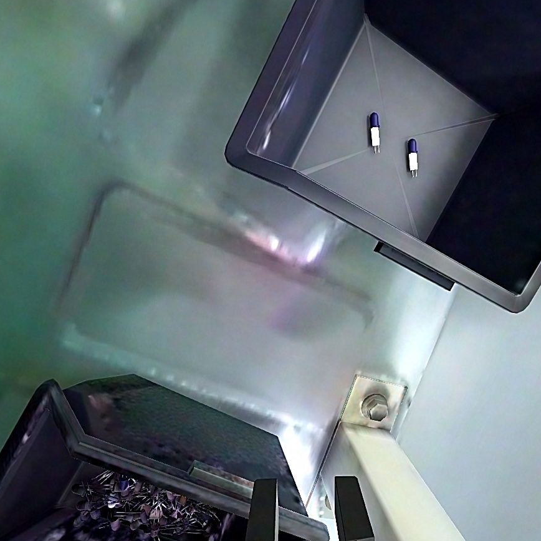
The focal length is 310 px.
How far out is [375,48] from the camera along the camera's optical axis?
17.3cm

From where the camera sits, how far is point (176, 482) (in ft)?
0.44

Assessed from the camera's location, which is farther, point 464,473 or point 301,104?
point 464,473

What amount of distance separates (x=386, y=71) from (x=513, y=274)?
13.2cm

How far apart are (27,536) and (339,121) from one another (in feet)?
0.98

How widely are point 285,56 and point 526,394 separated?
0.30 m

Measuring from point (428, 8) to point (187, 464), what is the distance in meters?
0.25

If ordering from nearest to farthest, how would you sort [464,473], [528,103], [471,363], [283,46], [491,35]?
[283,46] → [491,35] → [528,103] → [471,363] → [464,473]

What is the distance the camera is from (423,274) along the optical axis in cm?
12.9

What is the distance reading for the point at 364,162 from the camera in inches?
7.30

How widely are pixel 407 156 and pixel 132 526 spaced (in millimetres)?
290

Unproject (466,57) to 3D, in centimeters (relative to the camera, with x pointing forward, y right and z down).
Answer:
(16.1, 10.7, -11.7)

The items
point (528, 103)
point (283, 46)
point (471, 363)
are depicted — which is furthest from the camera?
point (471, 363)

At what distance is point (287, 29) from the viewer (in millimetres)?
122

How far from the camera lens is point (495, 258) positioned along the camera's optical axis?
5.95 inches

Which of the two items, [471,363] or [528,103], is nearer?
[528,103]

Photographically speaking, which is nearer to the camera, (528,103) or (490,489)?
(528,103)

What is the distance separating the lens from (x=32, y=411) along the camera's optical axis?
143mm

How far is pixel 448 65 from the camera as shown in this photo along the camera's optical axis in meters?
0.17

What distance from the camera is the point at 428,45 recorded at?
0.17 m

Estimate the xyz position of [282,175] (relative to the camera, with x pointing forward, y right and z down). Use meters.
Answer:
(0.115, 0.005, -0.036)

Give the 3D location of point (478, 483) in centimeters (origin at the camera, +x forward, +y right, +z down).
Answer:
(26.1, 17.9, 18.2)

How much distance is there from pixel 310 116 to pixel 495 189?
113 mm
